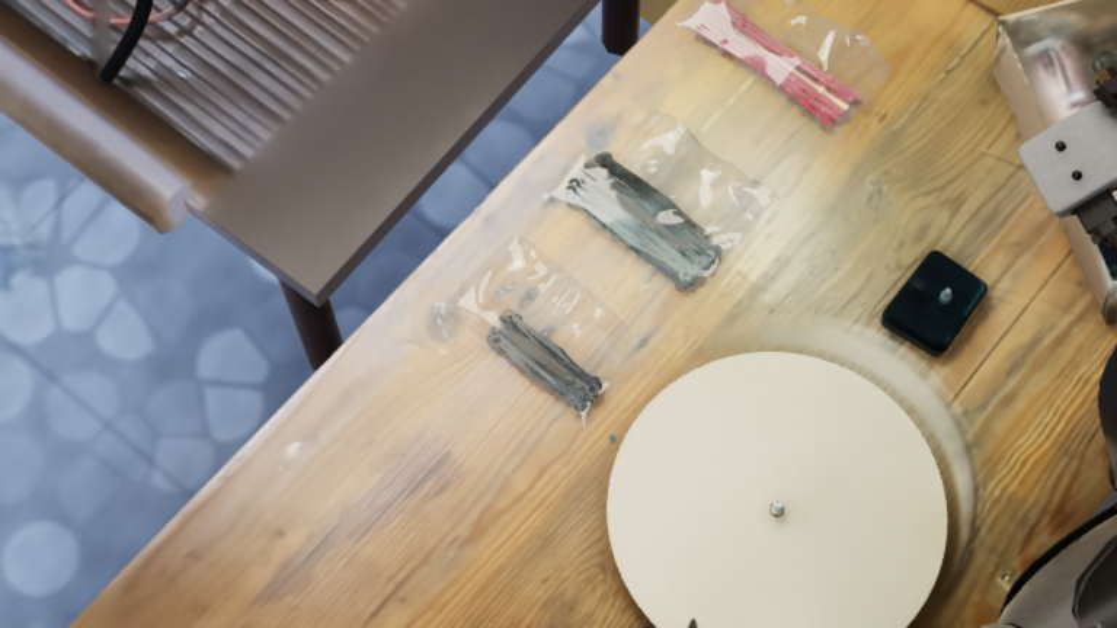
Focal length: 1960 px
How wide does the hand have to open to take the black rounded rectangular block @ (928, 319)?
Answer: The estimated width of the black rounded rectangular block @ (928, 319) is 0.05m.
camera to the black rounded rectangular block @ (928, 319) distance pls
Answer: The camera depth at the black rounded rectangular block @ (928, 319) is 1.27m.
